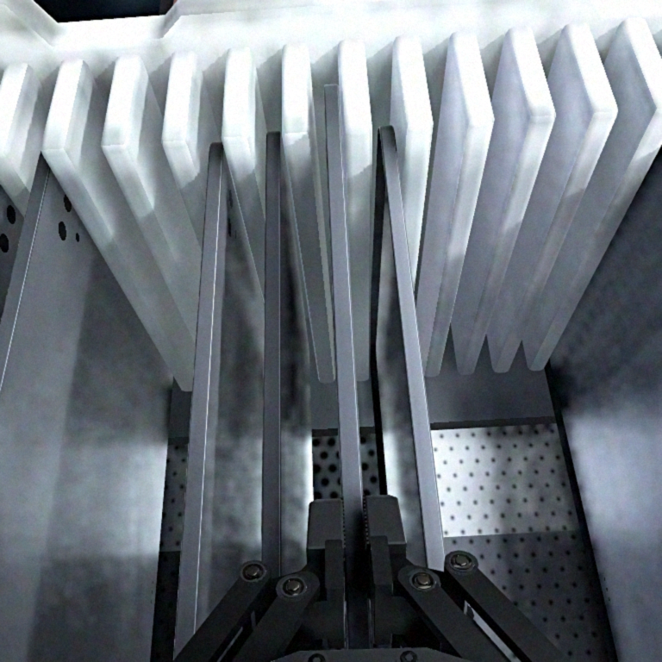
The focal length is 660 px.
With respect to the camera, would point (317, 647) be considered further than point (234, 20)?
No

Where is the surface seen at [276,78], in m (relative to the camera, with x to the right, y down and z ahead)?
(-0.023, -0.107, 0.281)

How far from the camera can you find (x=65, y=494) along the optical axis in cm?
25.8

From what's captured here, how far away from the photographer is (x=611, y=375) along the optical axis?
33.5cm

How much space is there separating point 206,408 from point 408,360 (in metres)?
0.065

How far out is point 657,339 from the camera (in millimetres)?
286

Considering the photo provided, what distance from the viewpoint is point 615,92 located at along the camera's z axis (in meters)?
0.272

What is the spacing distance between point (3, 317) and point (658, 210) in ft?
0.849

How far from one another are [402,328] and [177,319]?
209 mm

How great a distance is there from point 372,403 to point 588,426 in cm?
12.8

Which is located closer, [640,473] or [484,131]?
[484,131]

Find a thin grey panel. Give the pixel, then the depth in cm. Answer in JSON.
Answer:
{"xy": [354, 588], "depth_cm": 15.9}

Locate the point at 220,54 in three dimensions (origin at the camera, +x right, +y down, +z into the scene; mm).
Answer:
(-45, -112, 270)

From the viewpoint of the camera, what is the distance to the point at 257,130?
26.9cm

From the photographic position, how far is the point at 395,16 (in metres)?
0.258

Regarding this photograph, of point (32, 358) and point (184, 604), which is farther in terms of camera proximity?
point (32, 358)

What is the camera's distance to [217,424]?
220 mm

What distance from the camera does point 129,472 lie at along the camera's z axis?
0.338 meters
